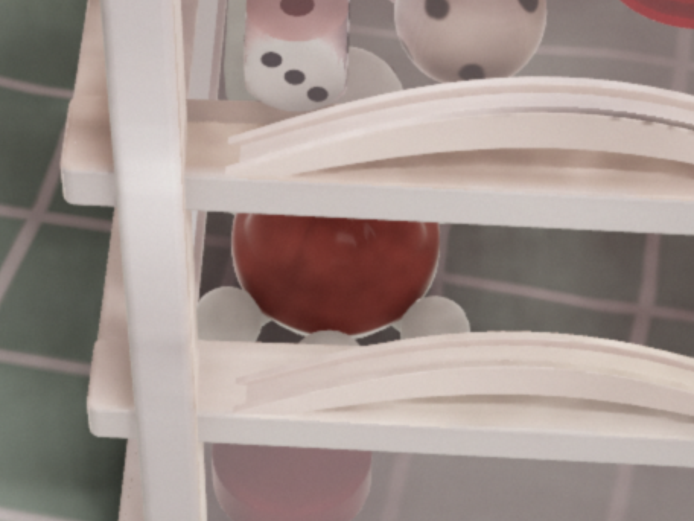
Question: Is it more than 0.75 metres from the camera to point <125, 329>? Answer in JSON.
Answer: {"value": false}

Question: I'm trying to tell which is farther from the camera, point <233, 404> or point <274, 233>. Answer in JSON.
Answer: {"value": "point <274, 233>"}

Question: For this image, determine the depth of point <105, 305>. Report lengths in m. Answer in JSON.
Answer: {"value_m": 0.431}

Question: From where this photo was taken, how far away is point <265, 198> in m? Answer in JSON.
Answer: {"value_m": 0.370}

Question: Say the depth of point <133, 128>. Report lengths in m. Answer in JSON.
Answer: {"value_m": 0.355}

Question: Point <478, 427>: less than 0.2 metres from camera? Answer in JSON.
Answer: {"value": false}

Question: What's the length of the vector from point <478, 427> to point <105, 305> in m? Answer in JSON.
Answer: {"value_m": 0.073}

